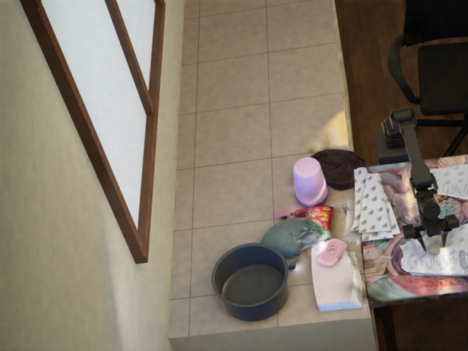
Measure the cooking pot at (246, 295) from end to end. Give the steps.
Real span ≈ 27.0 cm
Endpoints: (248, 243), (252, 321)
Apparent span = √((252 - 248)² + (321 - 243)²) = 78 px
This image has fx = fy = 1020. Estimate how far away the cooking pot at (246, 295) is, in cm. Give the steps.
Distance from the camera = focal length × real span / apparent span = 1020 × 27.0 / 78 = 353.1 cm
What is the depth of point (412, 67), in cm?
509.7
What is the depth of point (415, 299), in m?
3.360
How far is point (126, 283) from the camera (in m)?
2.980
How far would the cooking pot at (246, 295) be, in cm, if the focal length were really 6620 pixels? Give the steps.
Distance from the camera = focal length × real span / apparent span = 6620 × 27.0 / 78 = 2291.5 cm
